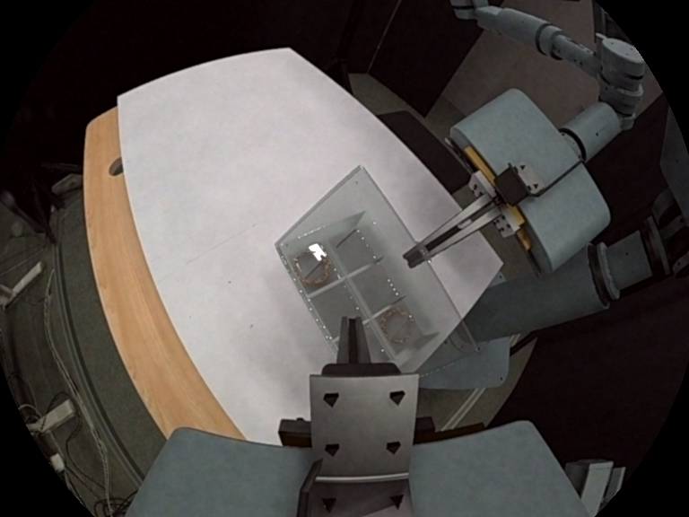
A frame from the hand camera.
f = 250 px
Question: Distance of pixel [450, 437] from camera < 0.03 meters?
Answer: No

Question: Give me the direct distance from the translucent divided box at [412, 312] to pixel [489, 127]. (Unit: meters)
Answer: Around 0.171 meters

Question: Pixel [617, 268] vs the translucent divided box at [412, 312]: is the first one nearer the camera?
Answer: No

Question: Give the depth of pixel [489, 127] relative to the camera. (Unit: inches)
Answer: Around 6.4 inches

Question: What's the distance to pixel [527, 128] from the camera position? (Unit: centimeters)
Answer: Around 15.0 centimeters

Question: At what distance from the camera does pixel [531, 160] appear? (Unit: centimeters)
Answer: Around 15.1 centimeters

